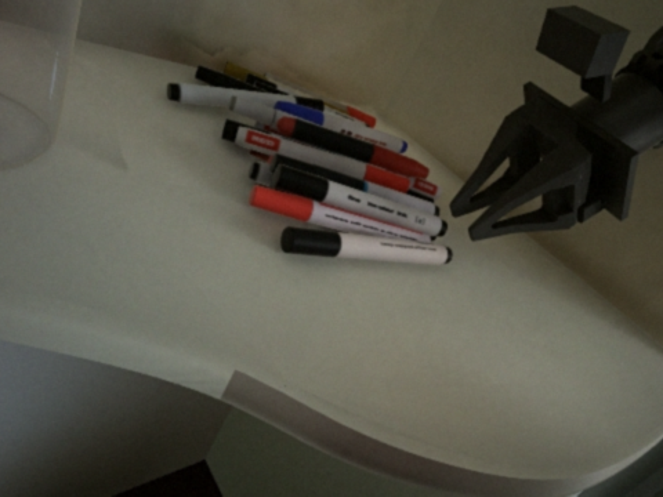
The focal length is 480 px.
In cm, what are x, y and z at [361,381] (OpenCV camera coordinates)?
(1.5, 6.4, 23.0)

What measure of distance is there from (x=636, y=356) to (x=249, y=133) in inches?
14.24

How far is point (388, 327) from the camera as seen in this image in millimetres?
273

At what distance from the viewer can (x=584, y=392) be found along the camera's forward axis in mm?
307

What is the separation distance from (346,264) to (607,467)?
7.49 inches

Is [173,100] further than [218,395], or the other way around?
[173,100]

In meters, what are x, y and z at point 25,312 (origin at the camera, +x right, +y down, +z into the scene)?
(-0.115, 0.024, 0.194)

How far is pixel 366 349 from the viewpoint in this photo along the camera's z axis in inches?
9.85

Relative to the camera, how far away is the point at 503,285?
0.386 m

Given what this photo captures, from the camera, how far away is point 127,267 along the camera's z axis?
8.97 inches

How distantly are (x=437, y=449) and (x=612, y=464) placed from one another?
0.126m

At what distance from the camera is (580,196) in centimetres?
31.4

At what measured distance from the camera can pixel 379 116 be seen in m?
0.637

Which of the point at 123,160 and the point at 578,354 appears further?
the point at 578,354

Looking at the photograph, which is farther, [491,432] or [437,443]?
[491,432]

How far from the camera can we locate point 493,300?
35.7 centimetres

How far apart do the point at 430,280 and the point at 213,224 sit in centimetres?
15.3
